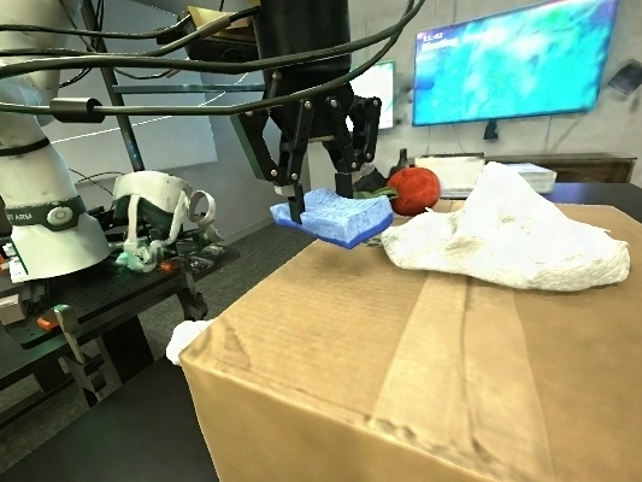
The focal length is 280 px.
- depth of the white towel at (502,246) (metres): 0.22
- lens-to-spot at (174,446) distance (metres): 0.40
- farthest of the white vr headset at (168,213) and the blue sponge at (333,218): white vr headset
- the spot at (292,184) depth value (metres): 0.25
